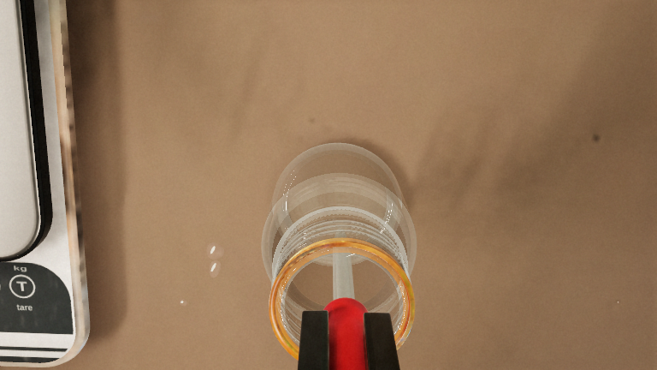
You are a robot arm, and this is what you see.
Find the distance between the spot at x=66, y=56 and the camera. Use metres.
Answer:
0.236 m
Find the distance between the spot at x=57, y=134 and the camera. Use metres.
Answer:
0.242 m
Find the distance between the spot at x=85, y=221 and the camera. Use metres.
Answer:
0.273 m
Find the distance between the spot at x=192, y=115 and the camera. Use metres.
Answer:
0.260 m
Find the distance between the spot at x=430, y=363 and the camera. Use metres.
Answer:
0.294 m
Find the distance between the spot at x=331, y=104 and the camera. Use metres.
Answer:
0.259 m
